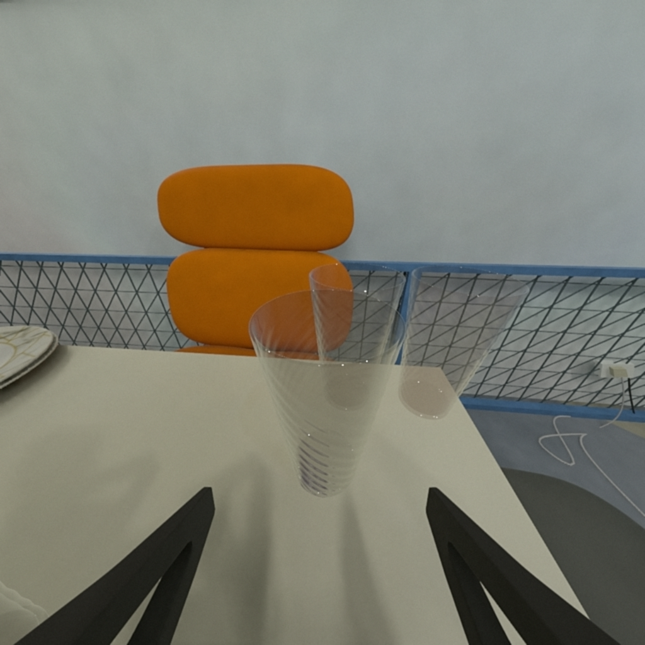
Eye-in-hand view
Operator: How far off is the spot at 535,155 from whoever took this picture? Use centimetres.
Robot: 67.2 cm
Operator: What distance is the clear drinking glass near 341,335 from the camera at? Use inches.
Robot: 6.5 in
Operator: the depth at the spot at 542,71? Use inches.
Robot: 23.1 in
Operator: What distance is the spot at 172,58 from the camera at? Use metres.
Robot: 0.643 m
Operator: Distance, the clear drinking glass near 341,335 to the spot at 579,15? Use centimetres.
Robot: 109.3 cm
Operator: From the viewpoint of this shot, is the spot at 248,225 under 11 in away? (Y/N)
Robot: N
